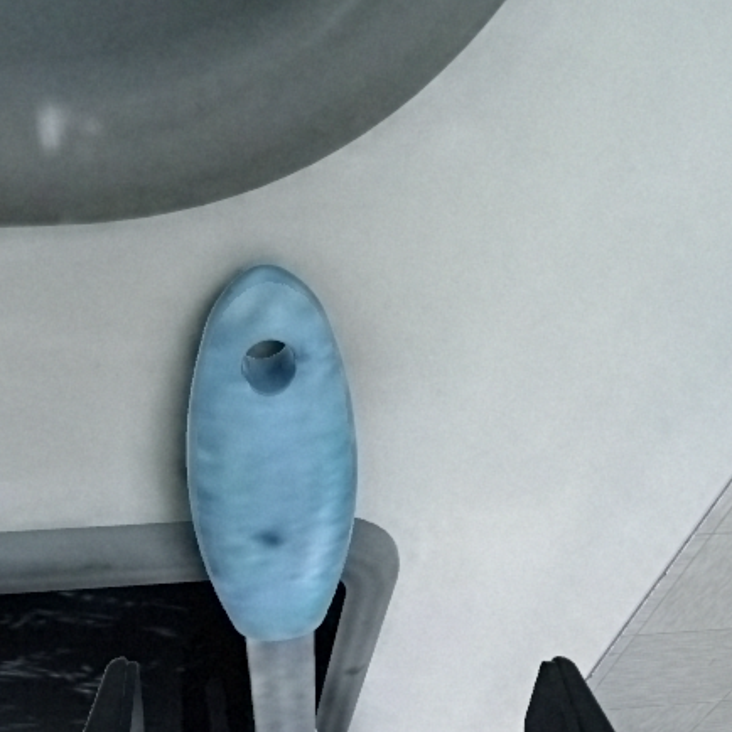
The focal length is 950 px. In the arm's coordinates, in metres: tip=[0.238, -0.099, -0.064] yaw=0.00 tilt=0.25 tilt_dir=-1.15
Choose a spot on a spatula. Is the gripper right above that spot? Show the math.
Spatula: at (272, 489)
Where the gripper would land: (310, 551)
Offset right in the image: about -0.005 m
Offset up in the image: about 0.011 m
Image right, in the arm's axes = (cos(yaw), sin(yaw)) = (cos(0.00), sin(0.00)) = (1.000, 0.000)
Image up, in the arm's axes = (-sin(yaw), cos(yaw)) = (0.000, 1.000)
Move = offset right * image right + offset up * image up = -0.005 * (1.000, 0.000) + 0.011 * (0.000, 1.000) = (-0.005, 0.011) m
New position = tip + move = (0.238, -0.099) + (-0.005, 0.011) = (0.233, -0.088) m
Distance to move = sqrt((-0.005)^2 + 0.011^2) = 0.012 m
Lined up (within 0.02 m)? 0.012 < 0.02, so yes
